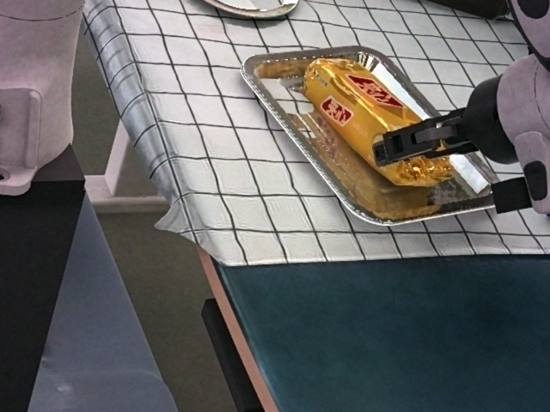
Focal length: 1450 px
Could you tell me how far apart the spot at pixel [315, 43] and the spot at pixel [493, 6] really are?
about 0.25 m

How far from the camera would you say the spot at pixel [315, 43] is?
about 1.49 m

How far is the spot at pixel [127, 153] to the spot at pixel [1, 149]?
about 1.12 m

Looking at this photo, what's the depth of the spot at pixel [49, 153]?
about 1.18 m

Identify whichever of the spot at pixel [1, 149] and the spot at pixel [493, 6] lies farther from the camera.
the spot at pixel [493, 6]

Next, the distance between the spot at pixel [1, 33] and the spot at pixel [49, 153].
about 0.12 m

